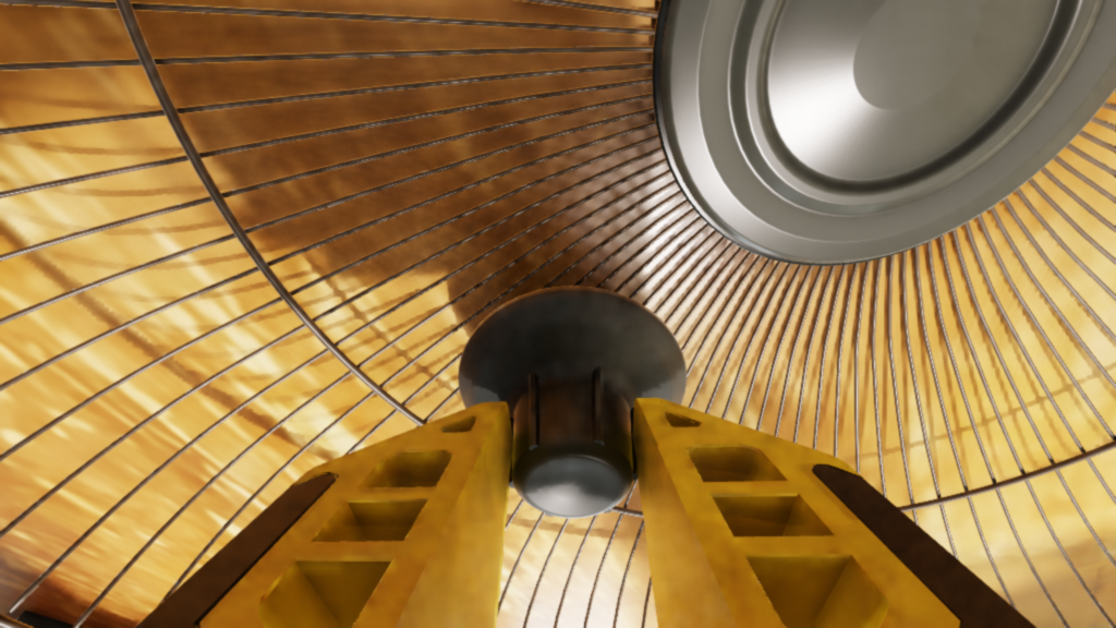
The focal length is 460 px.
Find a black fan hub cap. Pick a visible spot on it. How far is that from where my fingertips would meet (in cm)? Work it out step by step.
Where the fingertips would meet: at (571, 420), depth ≈ 9.7 cm
Black fan hub cap: at (583, 439), depth ≈ 8.8 cm
Forward = object depth - fingertip depth = 8.8 - 9.7 = -0.9 cm
Right of the fingertips ≈ 0.2 cm
Down from the fingertips ≈ 0.2 cm
Total distance = sqrt(forward^2 + right^2 + down^2) = sqrt((-0.9)^2 + 0.2^2 + 0.2^2) = 0.9 cm
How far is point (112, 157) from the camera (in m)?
0.114
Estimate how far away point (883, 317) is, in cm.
14.2
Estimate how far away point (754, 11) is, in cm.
9.2
